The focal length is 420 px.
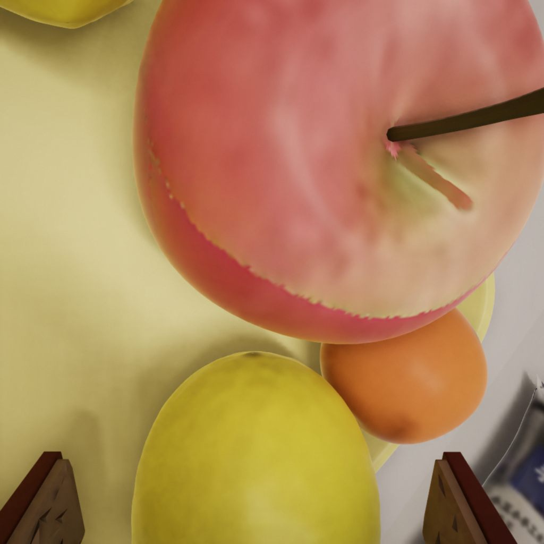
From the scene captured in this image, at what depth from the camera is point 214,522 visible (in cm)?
7.7

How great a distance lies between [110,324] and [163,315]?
14mm

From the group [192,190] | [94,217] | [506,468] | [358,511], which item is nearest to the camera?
[192,190]

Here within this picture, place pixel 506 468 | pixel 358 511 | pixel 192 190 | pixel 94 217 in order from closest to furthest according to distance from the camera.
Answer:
pixel 192 190 < pixel 358 511 < pixel 94 217 < pixel 506 468

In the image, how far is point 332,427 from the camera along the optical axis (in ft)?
0.295

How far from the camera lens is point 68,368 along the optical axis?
113mm

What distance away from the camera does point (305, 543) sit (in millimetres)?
78

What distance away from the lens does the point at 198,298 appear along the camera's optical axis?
0.403 feet

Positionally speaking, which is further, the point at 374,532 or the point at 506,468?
the point at 506,468

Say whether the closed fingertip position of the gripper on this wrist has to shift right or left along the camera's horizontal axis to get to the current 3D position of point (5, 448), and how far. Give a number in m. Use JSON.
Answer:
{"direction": "left", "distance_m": 0.065}

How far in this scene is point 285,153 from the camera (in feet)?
0.182

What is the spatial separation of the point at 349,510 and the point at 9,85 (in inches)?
4.74

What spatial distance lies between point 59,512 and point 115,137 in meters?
0.086

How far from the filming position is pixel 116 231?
0.369 ft

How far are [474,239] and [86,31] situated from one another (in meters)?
0.101

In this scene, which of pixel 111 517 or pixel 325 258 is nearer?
pixel 325 258

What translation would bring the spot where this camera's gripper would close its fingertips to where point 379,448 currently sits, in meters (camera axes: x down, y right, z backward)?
(0.010, 0.040, -0.049)

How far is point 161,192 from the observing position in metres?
0.064

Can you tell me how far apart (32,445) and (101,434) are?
0.67 inches

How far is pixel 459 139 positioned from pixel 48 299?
0.331 ft

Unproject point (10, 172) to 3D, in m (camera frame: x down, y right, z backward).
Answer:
(-0.024, -0.063, -0.102)

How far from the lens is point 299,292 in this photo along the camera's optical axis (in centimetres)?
6.5

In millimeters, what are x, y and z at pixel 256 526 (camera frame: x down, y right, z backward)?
(46, -3, -77)

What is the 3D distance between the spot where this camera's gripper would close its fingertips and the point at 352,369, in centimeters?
3.8

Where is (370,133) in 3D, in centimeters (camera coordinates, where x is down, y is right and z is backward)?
(-2.2, 1.5, -6.6)

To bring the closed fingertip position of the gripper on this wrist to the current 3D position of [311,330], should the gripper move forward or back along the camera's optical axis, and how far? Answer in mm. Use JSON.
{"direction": "back", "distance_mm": 19}
